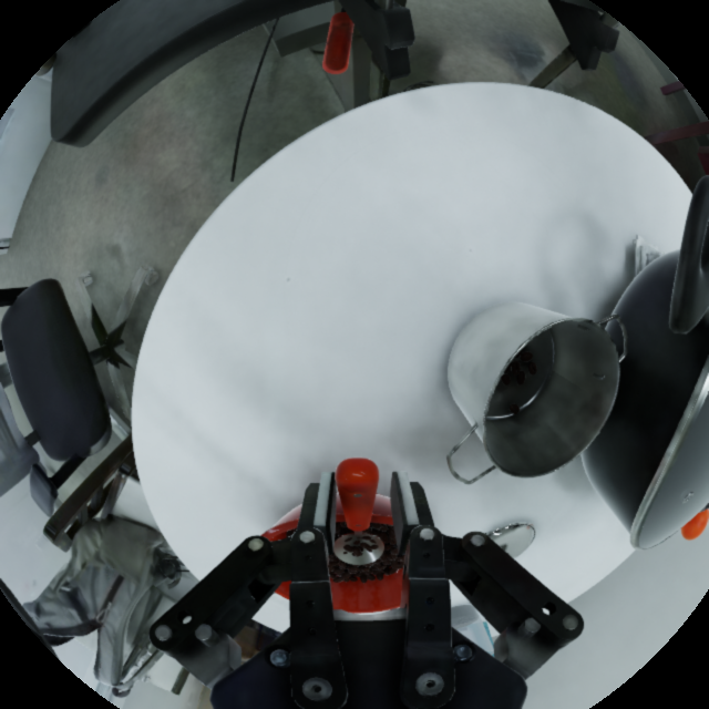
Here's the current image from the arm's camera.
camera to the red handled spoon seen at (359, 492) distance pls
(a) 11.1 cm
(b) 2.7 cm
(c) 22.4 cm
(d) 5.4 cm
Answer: (a)
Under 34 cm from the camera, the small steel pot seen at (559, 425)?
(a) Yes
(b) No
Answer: (a)
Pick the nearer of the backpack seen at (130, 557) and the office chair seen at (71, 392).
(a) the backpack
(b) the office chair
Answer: (a)
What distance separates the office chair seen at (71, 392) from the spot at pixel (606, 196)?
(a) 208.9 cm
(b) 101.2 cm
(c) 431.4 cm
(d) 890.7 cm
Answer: (b)
